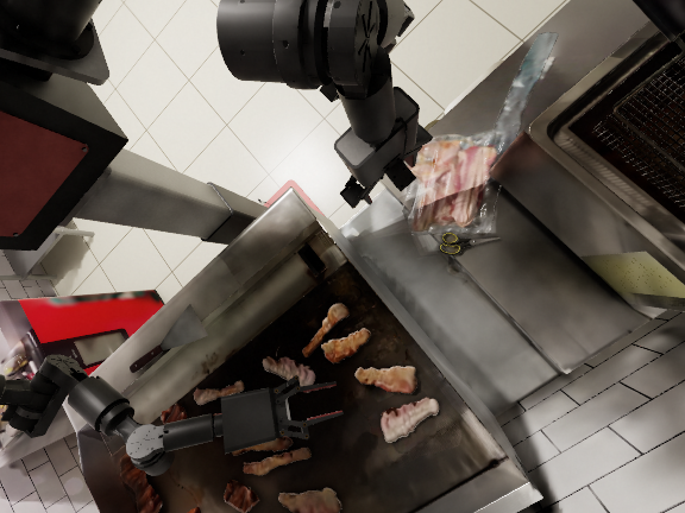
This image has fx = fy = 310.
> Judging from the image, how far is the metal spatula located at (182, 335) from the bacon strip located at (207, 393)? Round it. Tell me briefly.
Looks like 6 inches.
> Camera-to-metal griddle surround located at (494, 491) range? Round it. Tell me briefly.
23 inches or so.
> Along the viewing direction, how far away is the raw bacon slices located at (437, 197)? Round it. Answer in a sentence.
The raw bacon slices located at (437, 197) sit about 34 inches away.
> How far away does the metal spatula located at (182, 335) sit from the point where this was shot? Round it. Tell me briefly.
29 inches from the camera.
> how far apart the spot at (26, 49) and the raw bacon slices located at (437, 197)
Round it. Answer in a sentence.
My estimate is 33 inches.
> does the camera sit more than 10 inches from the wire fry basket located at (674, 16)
yes
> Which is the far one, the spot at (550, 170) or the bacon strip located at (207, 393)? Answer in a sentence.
The bacon strip located at (207, 393) is farther.
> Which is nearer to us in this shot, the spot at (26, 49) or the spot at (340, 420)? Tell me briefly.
Should be the spot at (26, 49).
